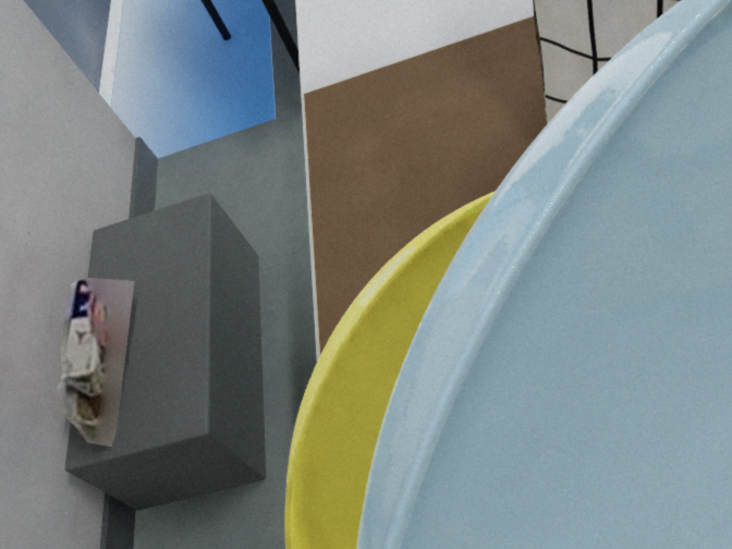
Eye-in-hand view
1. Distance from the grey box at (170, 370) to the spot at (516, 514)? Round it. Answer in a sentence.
The distance is about 119 cm.
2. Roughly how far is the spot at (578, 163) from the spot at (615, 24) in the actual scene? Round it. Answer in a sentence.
I'd say 37 cm.
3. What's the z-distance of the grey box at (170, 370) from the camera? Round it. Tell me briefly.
Close to 125 cm.
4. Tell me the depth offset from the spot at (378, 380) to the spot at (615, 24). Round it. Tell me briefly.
Approximately 16 cm.
